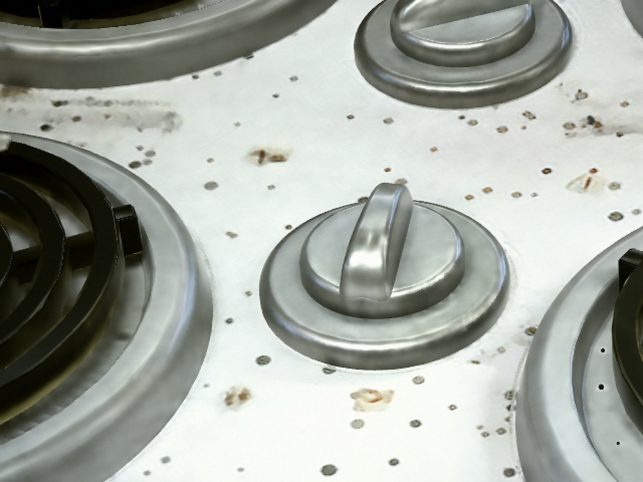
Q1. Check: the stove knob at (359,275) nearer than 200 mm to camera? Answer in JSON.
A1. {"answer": false}

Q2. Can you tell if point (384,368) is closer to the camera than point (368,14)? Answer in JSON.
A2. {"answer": true}

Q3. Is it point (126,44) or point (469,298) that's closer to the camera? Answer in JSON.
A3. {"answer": "point (469,298)"}

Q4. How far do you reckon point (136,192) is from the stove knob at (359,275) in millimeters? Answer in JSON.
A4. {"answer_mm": 64}

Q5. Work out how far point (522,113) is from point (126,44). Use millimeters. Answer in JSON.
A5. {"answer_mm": 100}

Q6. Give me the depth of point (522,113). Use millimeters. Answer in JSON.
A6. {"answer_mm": 528}

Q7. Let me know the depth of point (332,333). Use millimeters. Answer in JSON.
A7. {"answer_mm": 461}

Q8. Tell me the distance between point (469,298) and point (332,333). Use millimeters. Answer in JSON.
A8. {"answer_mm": 30}

